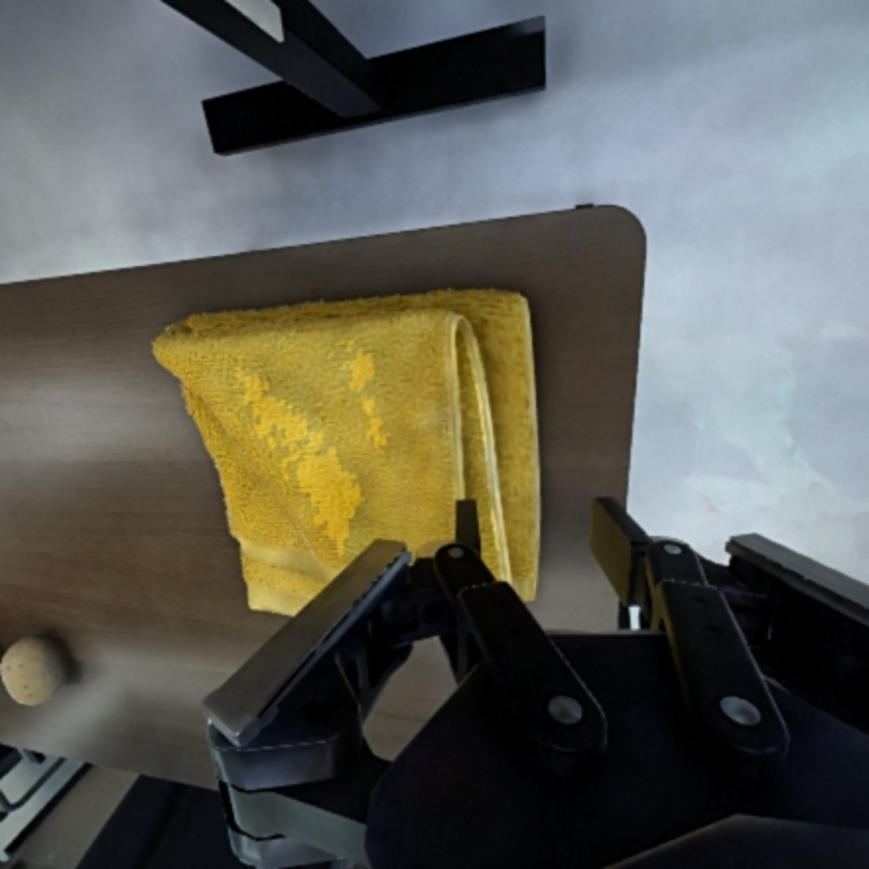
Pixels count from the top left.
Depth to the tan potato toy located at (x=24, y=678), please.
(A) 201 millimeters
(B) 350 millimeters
B
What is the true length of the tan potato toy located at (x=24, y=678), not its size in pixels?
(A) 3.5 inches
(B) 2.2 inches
B
